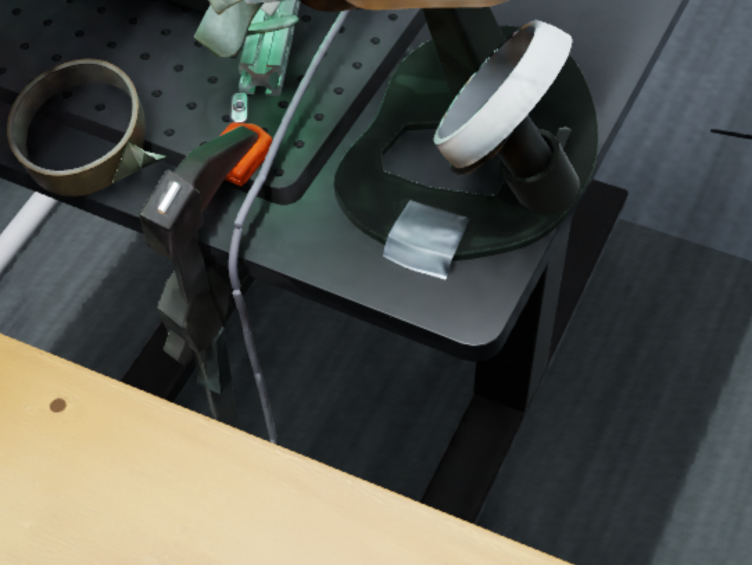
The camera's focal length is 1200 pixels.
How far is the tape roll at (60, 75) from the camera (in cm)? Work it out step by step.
Real span ≈ 8.0 cm
Opposite edges: (16, 158), (138, 98)
Apparent span = √((138 - 16)² + (158 - 98)²) = 136 px
Depth = focal length × real span / apparent span = 1200 × 8.0 / 136 = 70.6 cm
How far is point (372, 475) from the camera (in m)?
1.564
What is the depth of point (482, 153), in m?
0.602
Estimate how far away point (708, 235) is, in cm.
177.6
